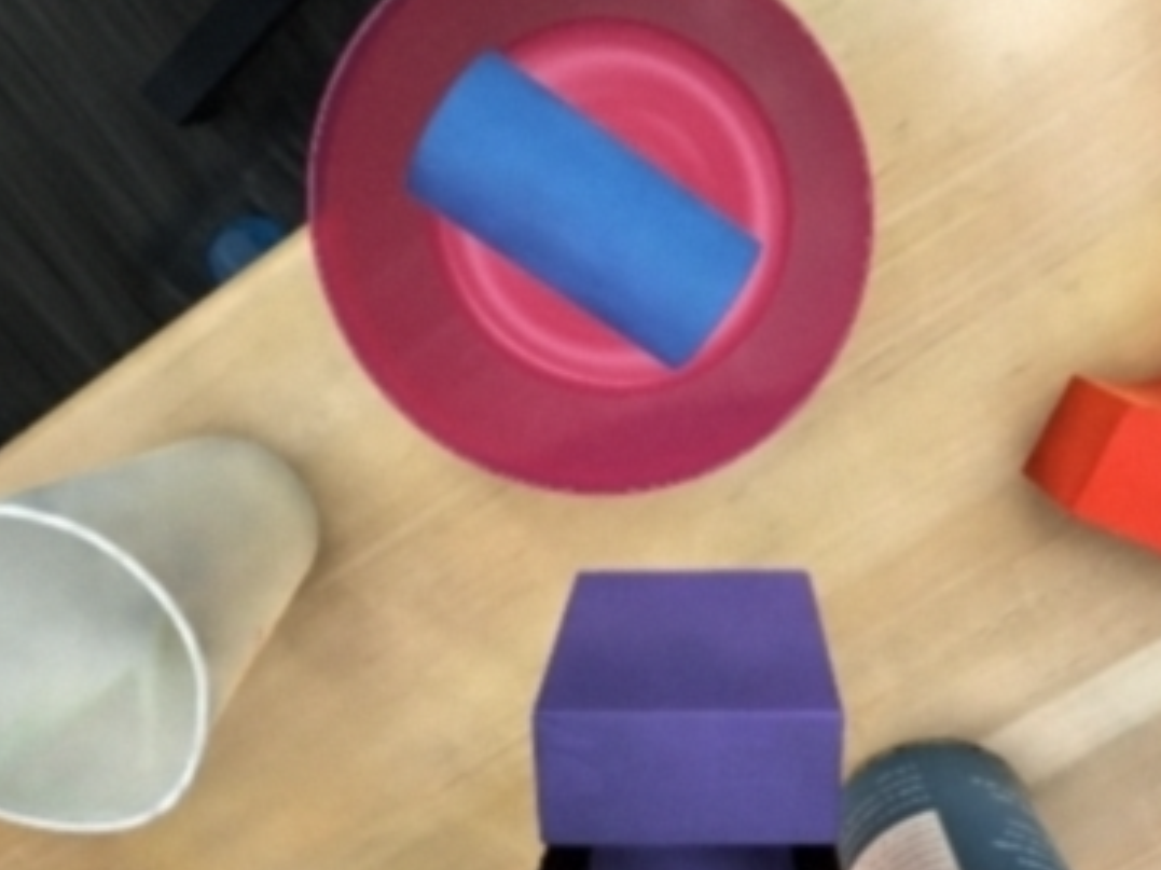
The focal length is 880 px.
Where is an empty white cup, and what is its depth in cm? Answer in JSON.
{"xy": [108, 635], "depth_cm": 25.1}
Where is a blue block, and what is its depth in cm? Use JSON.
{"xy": [664, 279], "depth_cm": 19.7}
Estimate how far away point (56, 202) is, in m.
1.211
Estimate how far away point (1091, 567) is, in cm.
28.9
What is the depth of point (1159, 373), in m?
0.271
